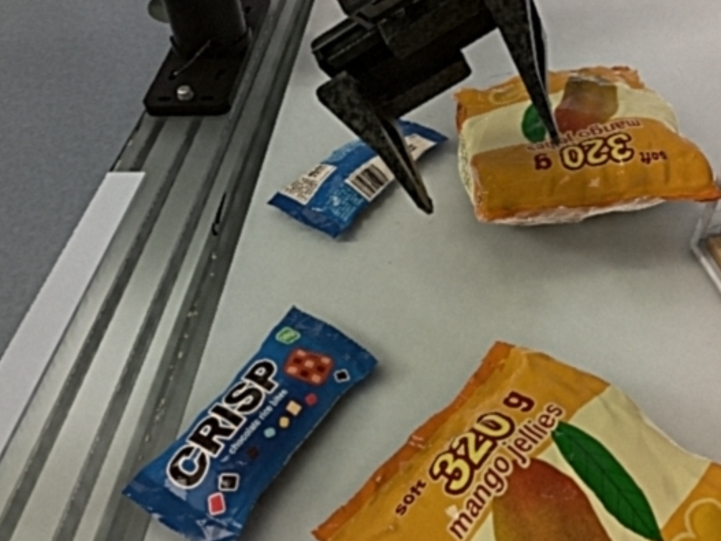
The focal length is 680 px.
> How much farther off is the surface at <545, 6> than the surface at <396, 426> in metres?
It's 0.297m farther away.
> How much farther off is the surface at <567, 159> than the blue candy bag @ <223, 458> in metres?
It's 0.058m farther away.
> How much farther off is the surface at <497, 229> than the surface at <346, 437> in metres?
It's 0.093m farther away.
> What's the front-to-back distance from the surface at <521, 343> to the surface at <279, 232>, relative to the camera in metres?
Around 0.084m, I think.
